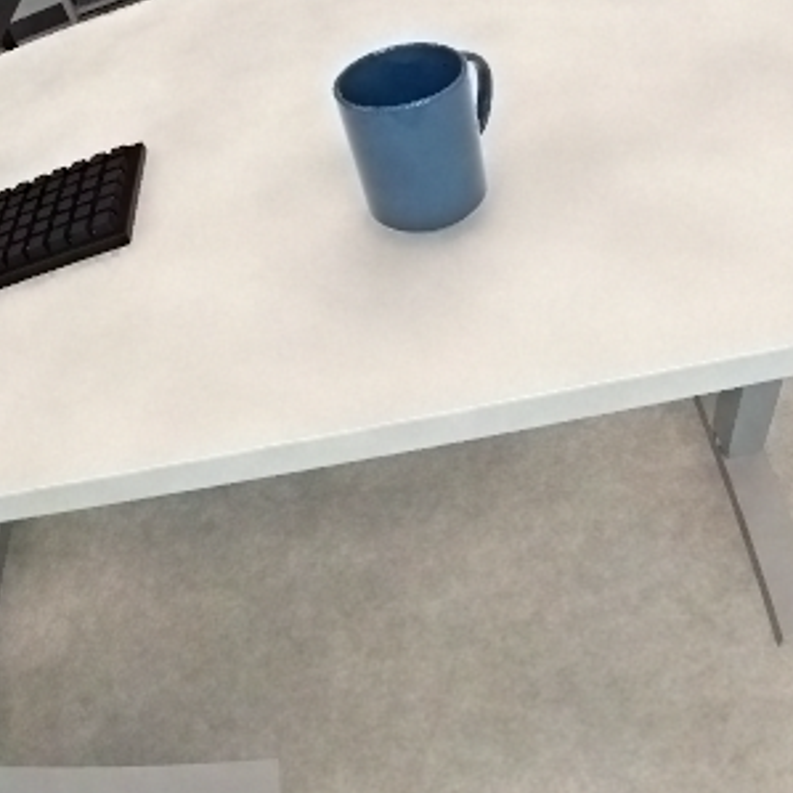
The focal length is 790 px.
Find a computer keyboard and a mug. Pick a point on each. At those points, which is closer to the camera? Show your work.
Computer keyboard: at (104, 202), depth: about 54.9 cm
Mug: at (423, 181), depth: about 44.3 cm
Depths: 44.3 < 54.9
Closer to the camera: mug
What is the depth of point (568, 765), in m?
0.92
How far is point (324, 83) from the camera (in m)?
0.63
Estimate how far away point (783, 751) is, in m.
0.86
